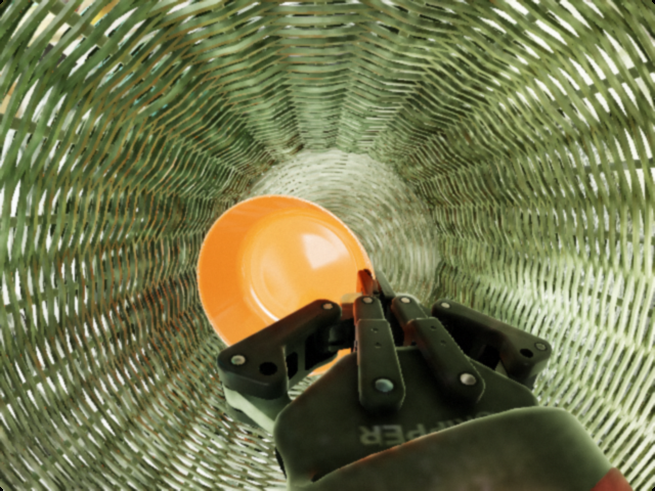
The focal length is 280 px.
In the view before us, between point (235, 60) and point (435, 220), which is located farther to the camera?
point (435, 220)

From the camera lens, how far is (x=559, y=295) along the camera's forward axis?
0.104m

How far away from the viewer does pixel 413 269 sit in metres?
0.225

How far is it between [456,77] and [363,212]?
0.451ft

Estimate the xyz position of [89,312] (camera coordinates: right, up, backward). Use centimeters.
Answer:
(-10.1, -2.8, -8.6)

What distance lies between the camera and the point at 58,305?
0.069 metres

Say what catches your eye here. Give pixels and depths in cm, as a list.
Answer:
- wicker basket [282, 126]: 14.6 cm

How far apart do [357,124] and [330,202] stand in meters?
0.074

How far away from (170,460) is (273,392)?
93mm

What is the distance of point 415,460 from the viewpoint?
31 mm

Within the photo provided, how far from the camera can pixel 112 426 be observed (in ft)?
0.258

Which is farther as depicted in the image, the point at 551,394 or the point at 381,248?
the point at 381,248

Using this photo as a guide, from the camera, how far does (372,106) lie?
0.127 meters

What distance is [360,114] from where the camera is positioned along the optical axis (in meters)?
0.138

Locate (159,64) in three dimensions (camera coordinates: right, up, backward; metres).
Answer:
(-0.052, 0.056, -0.063)

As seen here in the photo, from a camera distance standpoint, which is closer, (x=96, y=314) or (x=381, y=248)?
(x=96, y=314)

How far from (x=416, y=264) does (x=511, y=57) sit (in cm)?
18.0

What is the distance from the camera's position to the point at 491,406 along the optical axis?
2.44 inches
